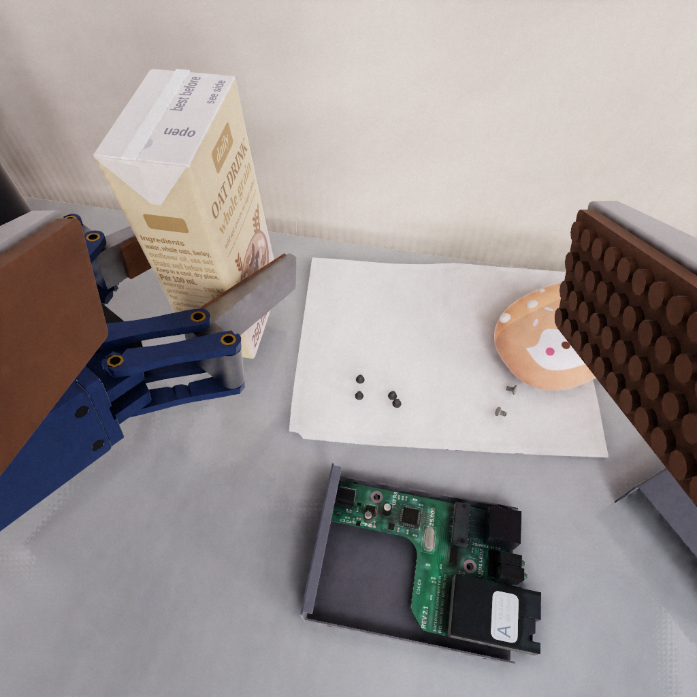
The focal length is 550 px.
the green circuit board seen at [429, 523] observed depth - 272 millimetres
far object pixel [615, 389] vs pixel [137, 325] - Pixel [137, 325]
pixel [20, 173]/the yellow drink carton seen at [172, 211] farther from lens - Pixel [20, 173]
